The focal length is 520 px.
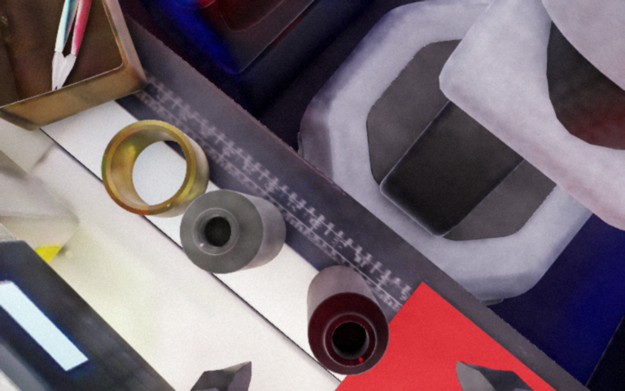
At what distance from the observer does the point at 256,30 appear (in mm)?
815

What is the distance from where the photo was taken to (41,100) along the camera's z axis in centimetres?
41.3

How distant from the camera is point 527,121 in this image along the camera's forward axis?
31.7 cm

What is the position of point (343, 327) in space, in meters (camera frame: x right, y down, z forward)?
(0.017, 0.075, 0.293)

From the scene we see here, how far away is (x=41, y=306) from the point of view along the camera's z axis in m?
0.275

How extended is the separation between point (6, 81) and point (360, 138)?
1.752 feet

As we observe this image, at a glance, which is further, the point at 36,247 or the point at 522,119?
the point at 36,247

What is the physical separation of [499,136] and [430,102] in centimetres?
51.7

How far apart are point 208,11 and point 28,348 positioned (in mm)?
537

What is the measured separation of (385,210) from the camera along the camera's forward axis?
0.846 m

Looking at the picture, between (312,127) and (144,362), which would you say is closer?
(144,362)

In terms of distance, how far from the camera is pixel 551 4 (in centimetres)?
23.7

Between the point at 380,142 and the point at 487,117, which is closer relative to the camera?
the point at 487,117

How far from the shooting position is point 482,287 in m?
0.858

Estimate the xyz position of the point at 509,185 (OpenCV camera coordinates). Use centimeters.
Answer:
(31.9, -1.6, 83.9)

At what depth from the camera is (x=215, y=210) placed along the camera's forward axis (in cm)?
31.0

